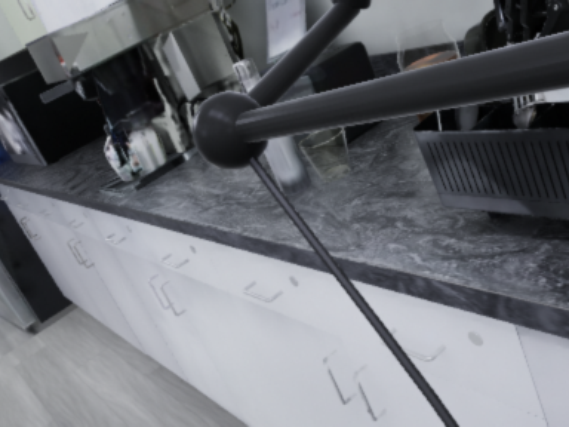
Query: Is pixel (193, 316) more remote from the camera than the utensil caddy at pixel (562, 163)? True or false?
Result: True.
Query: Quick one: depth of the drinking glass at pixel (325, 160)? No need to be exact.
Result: ~1.2 metres.
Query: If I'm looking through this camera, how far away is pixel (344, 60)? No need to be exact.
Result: ~1.3 metres.
